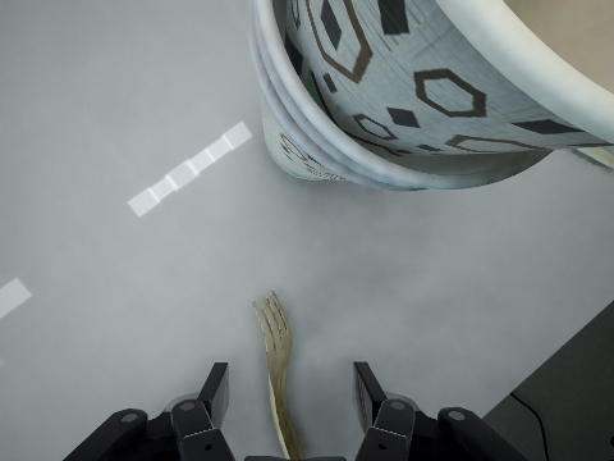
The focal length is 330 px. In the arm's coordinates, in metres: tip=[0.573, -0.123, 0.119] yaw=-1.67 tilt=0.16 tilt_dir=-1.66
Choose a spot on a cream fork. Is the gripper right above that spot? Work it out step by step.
Cream fork: pixel (276, 364)
Spot straight below the gripper: (283, 355)
Offset right in the image ~ -0.005 m
Offset up in the image ~ -0.003 m
Image right, in the arm's axes = (cos(yaw), sin(yaw)) = (cos(-1.67), sin(-1.67)) = (-0.099, -0.995)
Image up, in the arm's axes = (-sin(yaw), cos(yaw)) = (0.995, -0.099)
Move = offset right * image right + offset up * image up = -0.005 * (-0.099, -0.995) + (-0.003) * (0.995, -0.099) = (-0.002, 0.005) m
Target = tip + move = (0.573, -0.123) + (-0.002, 0.005) = (0.571, -0.118) m
Length of the move = sqrt((-0.002)**2 + 0.005**2) = 0.005 m
Lined up (within 0.02 m)? 0.005 < 0.02, so yes
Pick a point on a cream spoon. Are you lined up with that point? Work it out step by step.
Cream spoon: pixel (605, 158)
Spot straight below the gripper: (283, 355)
Offset right in the image ~ 0.227 m
Offset up in the image ~ 0.122 m
Image right, in the arm's axes = (cos(yaw), sin(yaw)) = (cos(-1.67), sin(-1.67)) = (-0.099, -0.995)
Image up, in the arm's axes = (-sin(yaw), cos(yaw)) = (0.995, -0.099)
Move = offset right * image right + offset up * image up = 0.227 * (-0.099, -0.995) + 0.122 * (0.995, -0.099) = (0.099, -0.238) m
Target = tip + move = (0.573, -0.123) + (0.099, -0.238) = (0.672, -0.361) m
Length of the move = sqrt(0.099**2 + (-0.238)**2) = 0.258 m
Lined up (within 0.02 m)? 0.258 >= 0.02, so no
